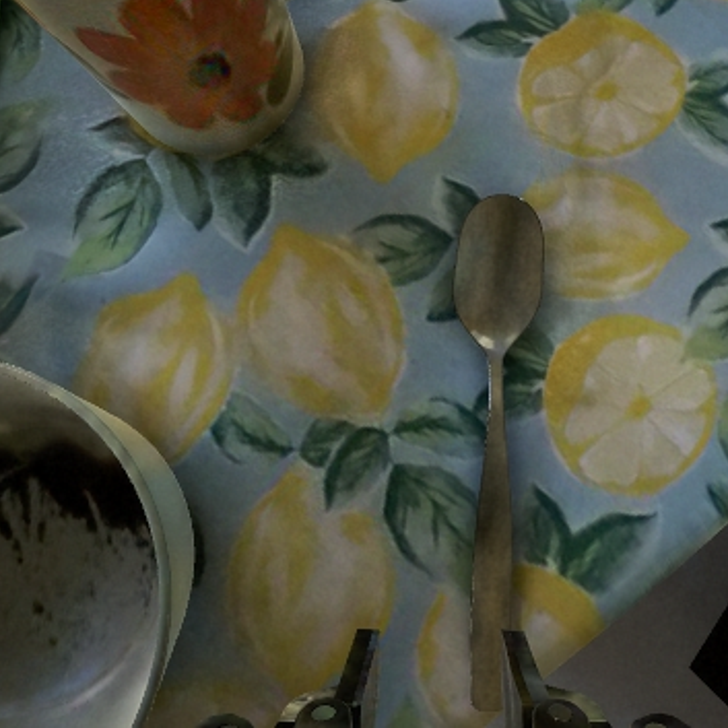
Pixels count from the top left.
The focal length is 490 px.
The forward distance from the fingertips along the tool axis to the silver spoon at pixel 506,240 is 4.3 centimeters.
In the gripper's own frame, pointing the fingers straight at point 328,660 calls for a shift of 4.4 centimeters left and 2.5 centimeters down.
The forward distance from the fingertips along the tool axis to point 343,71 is 5.5 centimeters.
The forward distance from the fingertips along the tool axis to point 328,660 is 4.8 centimeters.
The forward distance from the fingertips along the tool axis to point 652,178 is 5.8 centimeters.
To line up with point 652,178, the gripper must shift right.
